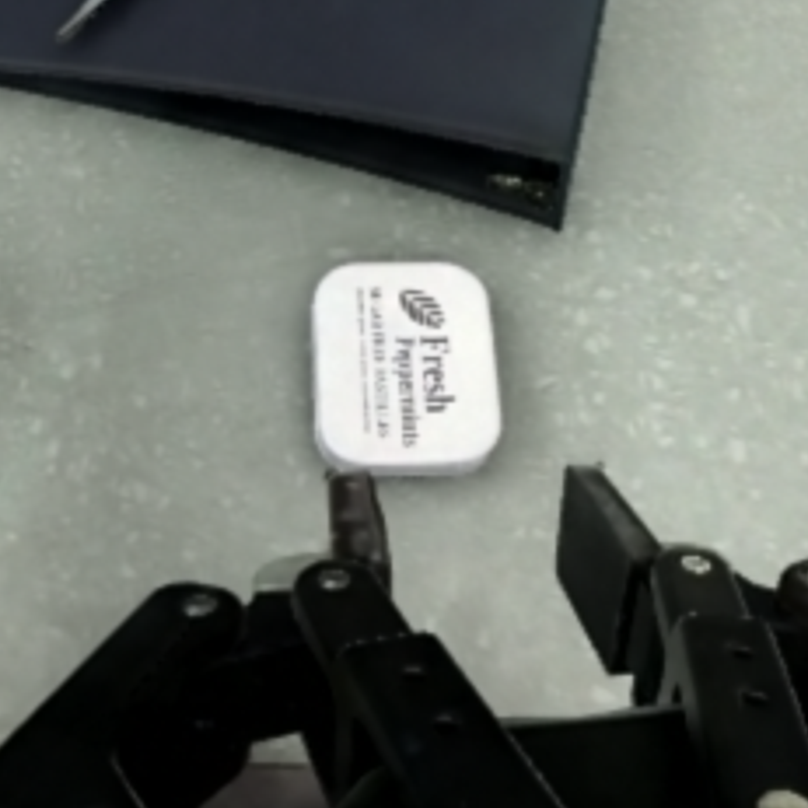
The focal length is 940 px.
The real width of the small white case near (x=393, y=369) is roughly 1.9 in.
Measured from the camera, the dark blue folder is 10.4 in away.
